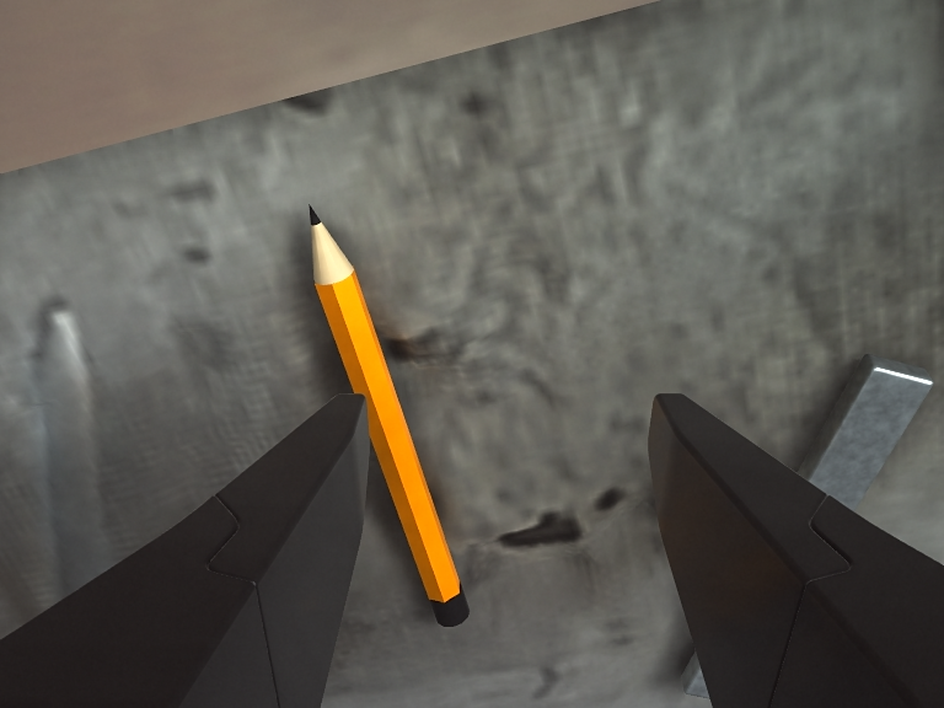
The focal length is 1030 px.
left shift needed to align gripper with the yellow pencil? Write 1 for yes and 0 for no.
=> 1
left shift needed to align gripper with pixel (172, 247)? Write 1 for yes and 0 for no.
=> 1
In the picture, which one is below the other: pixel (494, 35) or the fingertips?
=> the fingertips
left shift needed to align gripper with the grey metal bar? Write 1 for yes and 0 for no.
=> 0
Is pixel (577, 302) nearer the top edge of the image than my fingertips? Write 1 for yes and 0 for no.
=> 1
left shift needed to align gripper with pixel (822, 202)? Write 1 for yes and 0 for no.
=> 0
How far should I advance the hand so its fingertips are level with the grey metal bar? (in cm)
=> 4.8
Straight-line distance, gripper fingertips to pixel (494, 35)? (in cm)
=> 5.4
